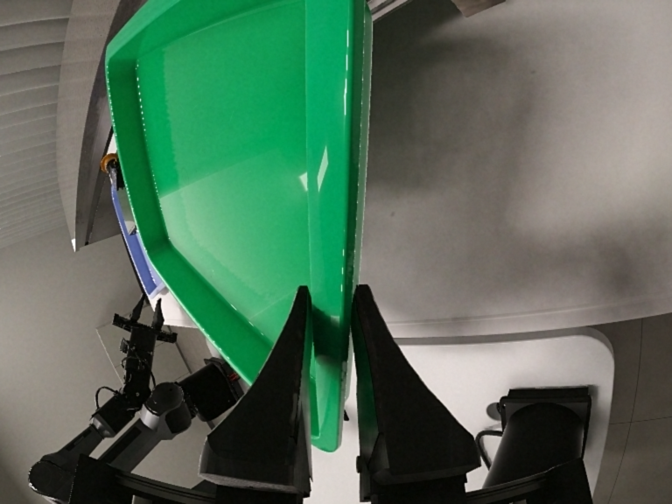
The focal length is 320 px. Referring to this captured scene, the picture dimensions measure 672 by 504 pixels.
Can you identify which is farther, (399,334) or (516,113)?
(399,334)

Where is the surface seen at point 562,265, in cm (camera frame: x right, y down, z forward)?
(15.2, 0.9, 17.6)

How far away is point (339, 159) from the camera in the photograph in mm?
66

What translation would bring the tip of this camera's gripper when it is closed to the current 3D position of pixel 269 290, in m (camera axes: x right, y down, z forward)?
(-0.038, 0.008, 0.071)

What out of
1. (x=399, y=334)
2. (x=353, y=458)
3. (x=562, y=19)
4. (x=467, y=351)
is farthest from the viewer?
(x=353, y=458)

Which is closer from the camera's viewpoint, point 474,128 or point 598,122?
point 598,122

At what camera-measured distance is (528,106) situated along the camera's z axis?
0.523 feet

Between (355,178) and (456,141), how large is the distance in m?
0.162

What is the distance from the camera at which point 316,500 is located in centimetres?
60.6

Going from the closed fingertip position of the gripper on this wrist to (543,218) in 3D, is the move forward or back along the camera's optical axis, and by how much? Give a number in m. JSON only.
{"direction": "forward", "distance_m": 0.059}

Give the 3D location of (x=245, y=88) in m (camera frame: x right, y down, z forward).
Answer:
(-0.041, -0.074, 0.128)

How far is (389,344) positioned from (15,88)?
169.5 cm

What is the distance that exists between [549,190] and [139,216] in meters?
0.376

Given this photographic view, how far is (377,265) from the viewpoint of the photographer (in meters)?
0.275

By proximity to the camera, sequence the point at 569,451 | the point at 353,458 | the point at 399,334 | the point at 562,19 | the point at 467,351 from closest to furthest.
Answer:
the point at 562,19 → the point at 569,451 → the point at 467,351 → the point at 399,334 → the point at 353,458

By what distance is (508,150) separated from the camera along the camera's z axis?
0.178 meters

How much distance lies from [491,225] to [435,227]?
0.142ft

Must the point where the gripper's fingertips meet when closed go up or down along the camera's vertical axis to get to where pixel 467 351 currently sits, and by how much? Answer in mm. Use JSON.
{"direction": "down", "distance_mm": 69}

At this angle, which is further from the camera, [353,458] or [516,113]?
[353,458]

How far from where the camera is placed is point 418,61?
0.634ft

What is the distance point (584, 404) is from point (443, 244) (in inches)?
6.87

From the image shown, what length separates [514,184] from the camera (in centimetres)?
18.3

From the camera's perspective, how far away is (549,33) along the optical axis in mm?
132

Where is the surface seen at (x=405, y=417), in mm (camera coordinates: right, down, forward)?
(15, 36, 62)

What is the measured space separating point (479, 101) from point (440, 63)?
3.8cm

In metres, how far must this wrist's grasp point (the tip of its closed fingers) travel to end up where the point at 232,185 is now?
0.094

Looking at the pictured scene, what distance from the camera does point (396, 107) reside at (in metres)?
0.217
